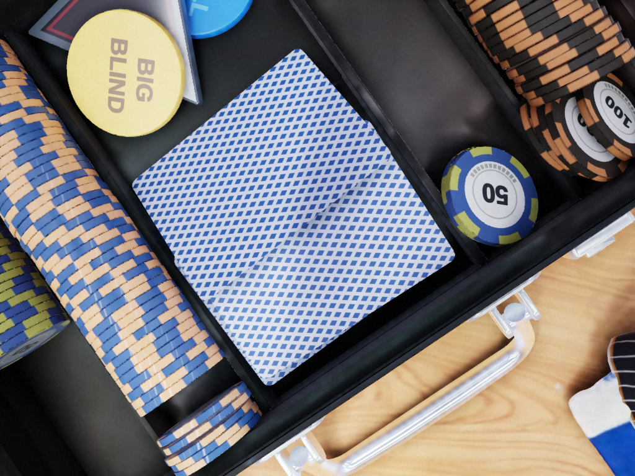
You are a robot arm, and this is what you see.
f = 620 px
distance from the blue white cloth at <609, 426> to the yellow round button at <107, 63> in millimeters?
Looks like 246mm.

Along the viewing direction, how far away is the yellow round button at <107, 63> in millimeters?
About 245mm from the camera.

What is the true 3D distance from the surface at <407, 211> to the blue poker chip at <475, 201> in millimeters?
Just about 25mm.

From this vantage point, how far off is the blue white cloth at <609, 426> in millimeters?
Roughly 249mm from the viewpoint.

Give me the range from the camera to the blue poker chip at <475, 201>. Give it in millimeters.
Around 232mm.

Range to the surface at <427, 370> in millimeters?
About 262mm from the camera.

Let me know the depth of the surface at <407, 211>. Give it in millimeters.
Roughly 236mm from the viewpoint.

The surface at <298, 215>: less than 400mm from camera? Answer yes or no.
yes

